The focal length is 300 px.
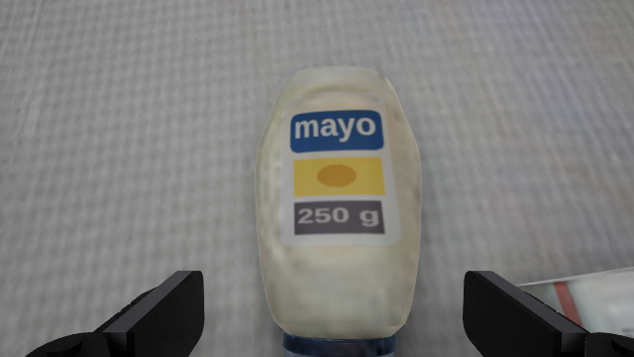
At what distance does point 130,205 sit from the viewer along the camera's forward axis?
16.7 cm

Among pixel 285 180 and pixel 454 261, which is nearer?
pixel 285 180

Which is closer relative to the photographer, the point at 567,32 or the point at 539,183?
the point at 539,183

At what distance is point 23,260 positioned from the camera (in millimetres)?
158

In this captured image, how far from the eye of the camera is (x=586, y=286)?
10.5 cm

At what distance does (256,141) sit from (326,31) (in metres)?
0.092

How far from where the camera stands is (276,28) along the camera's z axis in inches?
8.15

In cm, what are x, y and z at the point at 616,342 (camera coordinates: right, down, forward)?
(5.3, 2.9, 5.4)

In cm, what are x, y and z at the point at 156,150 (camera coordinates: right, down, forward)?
(-9.4, -1.7, 17.8)

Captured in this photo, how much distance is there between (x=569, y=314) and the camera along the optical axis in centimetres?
10.6

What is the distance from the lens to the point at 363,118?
0.433 ft

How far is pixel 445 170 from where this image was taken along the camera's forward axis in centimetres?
16.8

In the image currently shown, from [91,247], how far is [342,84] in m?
0.153

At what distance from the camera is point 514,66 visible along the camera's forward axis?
7.50 inches

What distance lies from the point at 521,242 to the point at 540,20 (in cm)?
15.3

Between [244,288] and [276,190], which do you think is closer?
[276,190]

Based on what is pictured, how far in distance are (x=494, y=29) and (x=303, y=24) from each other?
0.127 metres
